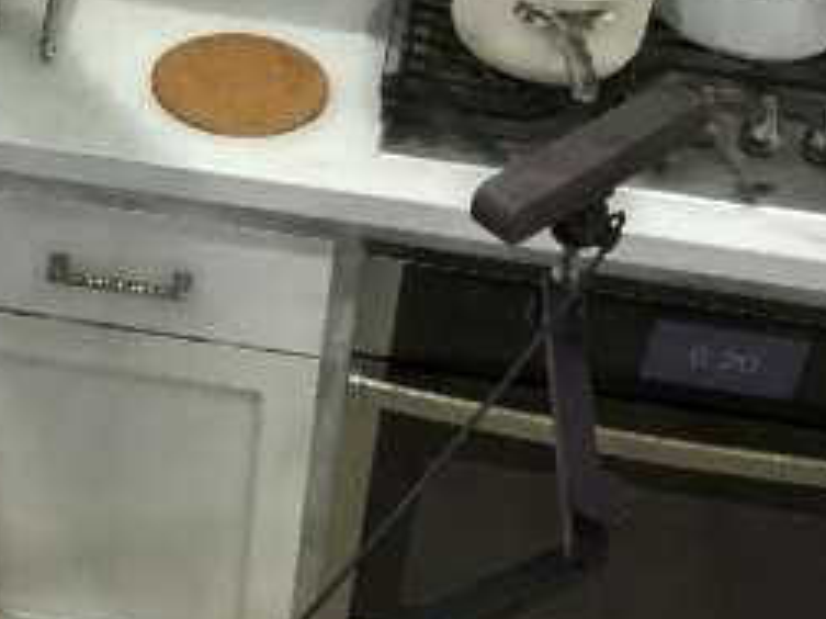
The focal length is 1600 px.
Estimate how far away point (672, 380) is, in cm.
165.0
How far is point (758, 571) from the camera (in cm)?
181.3
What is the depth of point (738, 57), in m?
1.747
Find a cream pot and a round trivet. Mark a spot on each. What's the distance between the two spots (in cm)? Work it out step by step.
Cream pot: at (600, 31), depth ≈ 156.1 cm
Round trivet: at (241, 107), depth ≈ 161.1 cm
Difference across the image ≈ 35.9 cm
Depth difference = 161.1 − 156.1 = 5.0 cm
Total distance = √(difference across the image² + depth difference²) = √(35.9² + 5.0²) = 36.2 cm
